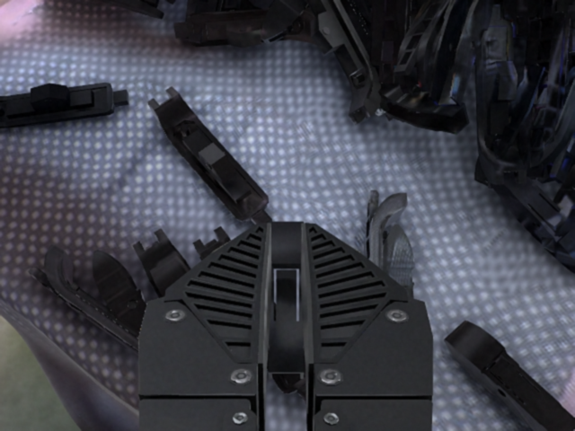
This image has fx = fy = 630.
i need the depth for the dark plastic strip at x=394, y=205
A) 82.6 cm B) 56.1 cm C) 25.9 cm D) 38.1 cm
C
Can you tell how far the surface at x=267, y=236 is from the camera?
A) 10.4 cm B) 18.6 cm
B
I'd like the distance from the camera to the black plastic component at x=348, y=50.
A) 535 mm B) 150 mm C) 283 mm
C
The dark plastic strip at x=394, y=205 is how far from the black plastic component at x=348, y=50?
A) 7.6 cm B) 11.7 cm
A
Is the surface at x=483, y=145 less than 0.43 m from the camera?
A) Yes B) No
A
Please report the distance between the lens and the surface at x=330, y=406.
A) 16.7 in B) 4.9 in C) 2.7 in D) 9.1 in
B
